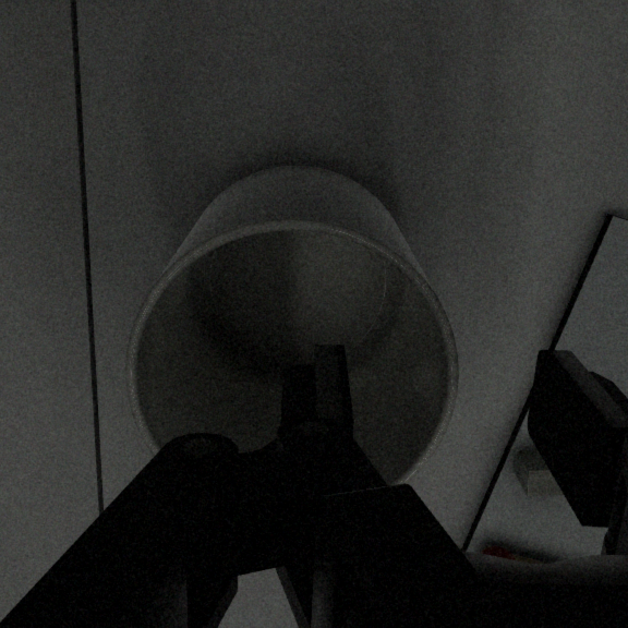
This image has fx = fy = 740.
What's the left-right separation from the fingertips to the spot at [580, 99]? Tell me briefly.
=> Looks like 6.4 cm to the right.
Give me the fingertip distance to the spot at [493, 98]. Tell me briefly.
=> Approximately 12.6 cm.
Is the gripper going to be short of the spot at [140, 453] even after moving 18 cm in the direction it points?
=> no
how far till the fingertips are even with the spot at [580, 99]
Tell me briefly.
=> 10.8 cm or so.
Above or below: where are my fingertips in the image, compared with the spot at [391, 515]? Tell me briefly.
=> In the image, the fingertips are above the spot at [391, 515].
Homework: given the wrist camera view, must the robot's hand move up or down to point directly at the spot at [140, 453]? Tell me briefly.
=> The answer is down.
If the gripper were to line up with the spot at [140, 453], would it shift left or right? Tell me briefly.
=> Pretty sure it's left.
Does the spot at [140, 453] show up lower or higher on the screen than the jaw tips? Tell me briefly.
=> In the picture, the spot at [140, 453] appears lower than the jaw tips.
